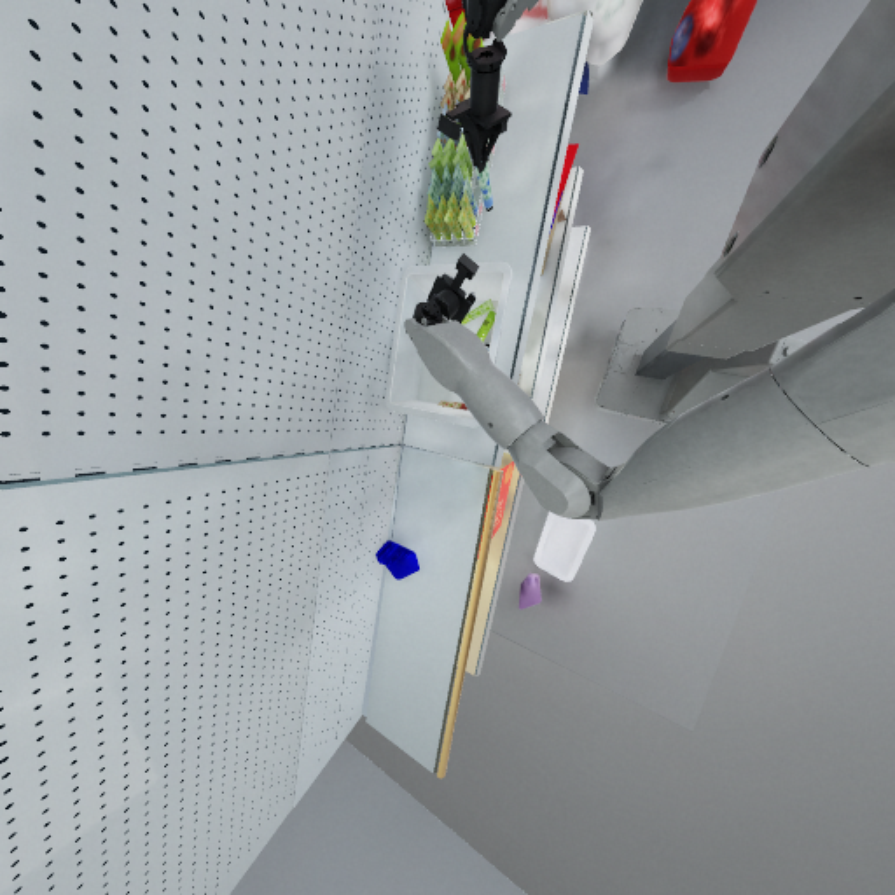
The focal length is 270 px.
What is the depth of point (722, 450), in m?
0.27
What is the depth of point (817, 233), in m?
0.32
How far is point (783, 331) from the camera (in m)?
0.54
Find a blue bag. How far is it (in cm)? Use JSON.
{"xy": [387, 556], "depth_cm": 97.1}
